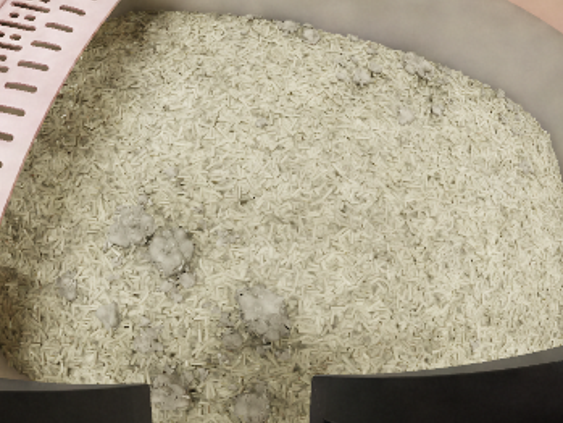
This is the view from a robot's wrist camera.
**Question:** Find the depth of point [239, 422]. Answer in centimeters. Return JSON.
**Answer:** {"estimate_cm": 17.6}

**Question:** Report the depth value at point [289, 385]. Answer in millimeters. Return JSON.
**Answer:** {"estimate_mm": 186}

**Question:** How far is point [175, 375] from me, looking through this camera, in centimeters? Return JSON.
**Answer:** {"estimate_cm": 17.6}

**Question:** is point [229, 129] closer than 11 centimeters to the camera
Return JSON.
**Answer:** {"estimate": false}

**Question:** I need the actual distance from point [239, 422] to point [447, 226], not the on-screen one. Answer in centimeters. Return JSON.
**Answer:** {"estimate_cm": 17.2}

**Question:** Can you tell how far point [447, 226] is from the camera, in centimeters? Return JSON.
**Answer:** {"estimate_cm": 22.5}

